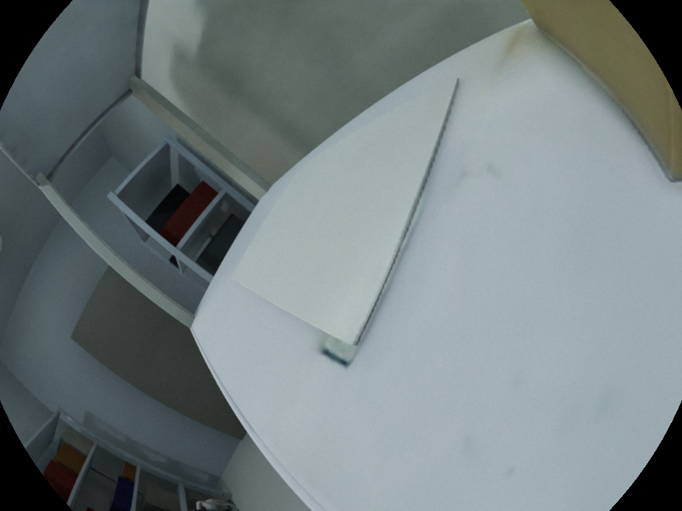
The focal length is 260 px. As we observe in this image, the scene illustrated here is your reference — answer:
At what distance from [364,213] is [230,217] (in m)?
1.227

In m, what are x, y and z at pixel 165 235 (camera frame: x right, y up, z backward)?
(-0.799, 0.092, -0.971)

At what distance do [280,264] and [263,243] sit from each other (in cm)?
10.8

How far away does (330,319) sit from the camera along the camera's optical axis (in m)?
0.124

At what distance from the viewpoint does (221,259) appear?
1.167 metres

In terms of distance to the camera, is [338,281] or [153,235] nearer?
[338,281]

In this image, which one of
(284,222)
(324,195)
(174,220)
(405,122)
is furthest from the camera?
(174,220)

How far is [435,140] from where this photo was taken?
14.1 centimetres

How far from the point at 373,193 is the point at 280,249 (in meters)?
0.122

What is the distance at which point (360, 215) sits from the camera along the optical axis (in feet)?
0.524

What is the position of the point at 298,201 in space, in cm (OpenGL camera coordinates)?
(-5.0, 6.3, -29.5)

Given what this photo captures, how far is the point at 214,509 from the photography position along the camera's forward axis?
9.70 inches

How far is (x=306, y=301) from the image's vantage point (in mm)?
152

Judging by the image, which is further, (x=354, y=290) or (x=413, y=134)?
(x=413, y=134)

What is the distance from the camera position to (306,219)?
236 millimetres

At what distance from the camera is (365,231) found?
0.144 m

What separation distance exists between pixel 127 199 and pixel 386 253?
1.401 metres
